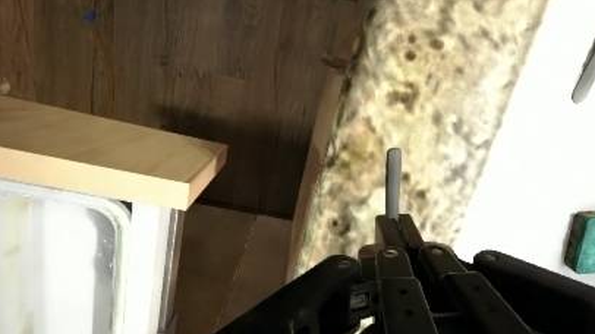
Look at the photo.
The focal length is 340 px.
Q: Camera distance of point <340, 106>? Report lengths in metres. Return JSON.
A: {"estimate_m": 0.186}
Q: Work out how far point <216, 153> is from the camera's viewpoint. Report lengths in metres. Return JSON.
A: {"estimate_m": 0.310}
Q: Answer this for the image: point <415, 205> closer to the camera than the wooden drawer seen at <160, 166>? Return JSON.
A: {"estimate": true}
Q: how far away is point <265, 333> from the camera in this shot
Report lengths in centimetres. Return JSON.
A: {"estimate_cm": 8.7}
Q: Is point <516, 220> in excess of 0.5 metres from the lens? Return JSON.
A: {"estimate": false}
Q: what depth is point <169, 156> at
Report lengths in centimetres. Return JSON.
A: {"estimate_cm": 27.7}
